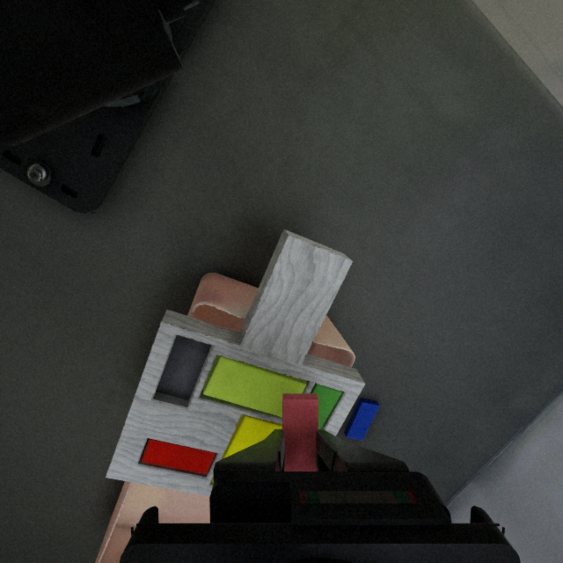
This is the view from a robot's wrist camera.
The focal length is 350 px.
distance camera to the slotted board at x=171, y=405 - 8.2 inches
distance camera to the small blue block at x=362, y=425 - 13.2 inches
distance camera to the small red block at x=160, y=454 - 8.7 inches
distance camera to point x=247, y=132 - 9.5 inches
